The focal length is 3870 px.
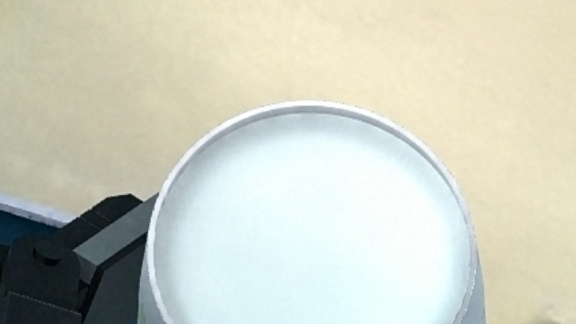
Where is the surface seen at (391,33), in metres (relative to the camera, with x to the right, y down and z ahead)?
(0.023, -0.028, 0.848)

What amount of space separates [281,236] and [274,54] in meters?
0.232

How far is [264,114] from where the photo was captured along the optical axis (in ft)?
2.045

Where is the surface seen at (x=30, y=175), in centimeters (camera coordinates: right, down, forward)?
(-5.6, 0.3, 84.1)

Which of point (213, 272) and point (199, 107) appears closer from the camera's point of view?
point (213, 272)

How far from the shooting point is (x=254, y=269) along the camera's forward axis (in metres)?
0.616

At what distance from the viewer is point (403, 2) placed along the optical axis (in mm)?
850

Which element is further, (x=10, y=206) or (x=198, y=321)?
(x=10, y=206)

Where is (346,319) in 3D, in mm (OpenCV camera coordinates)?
(9, 25, 613)

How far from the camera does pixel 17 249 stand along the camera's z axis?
0.637 metres

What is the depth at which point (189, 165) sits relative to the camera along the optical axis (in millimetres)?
623

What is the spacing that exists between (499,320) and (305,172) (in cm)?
20.8

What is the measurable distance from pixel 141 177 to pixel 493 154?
0.250ft

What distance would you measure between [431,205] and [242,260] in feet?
0.104

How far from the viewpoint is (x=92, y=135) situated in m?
0.843

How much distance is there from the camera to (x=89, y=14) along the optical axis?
853 mm

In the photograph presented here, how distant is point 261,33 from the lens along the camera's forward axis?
2.787 feet

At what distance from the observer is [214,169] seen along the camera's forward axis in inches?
24.51

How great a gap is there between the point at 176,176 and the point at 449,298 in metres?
0.048
